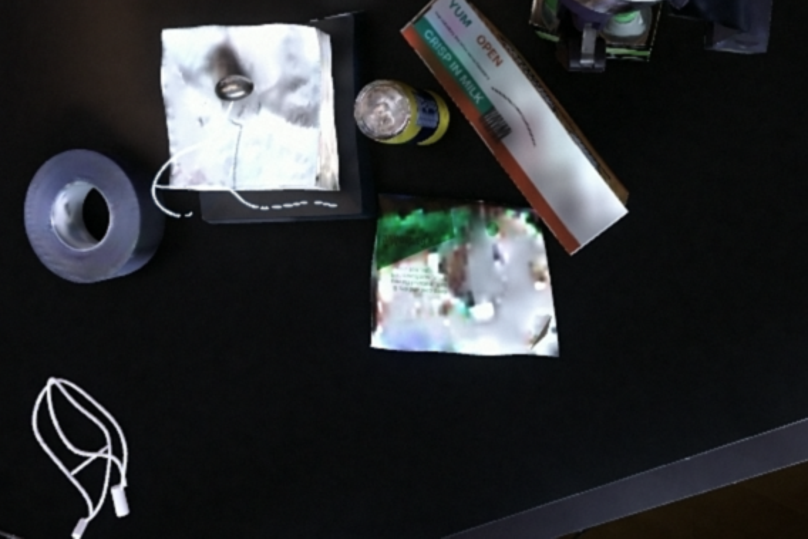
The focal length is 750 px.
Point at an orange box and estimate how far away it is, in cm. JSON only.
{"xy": [470, 44], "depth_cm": 50.7}
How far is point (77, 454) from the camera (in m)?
0.93
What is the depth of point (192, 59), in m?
0.77
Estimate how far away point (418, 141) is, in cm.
75.7
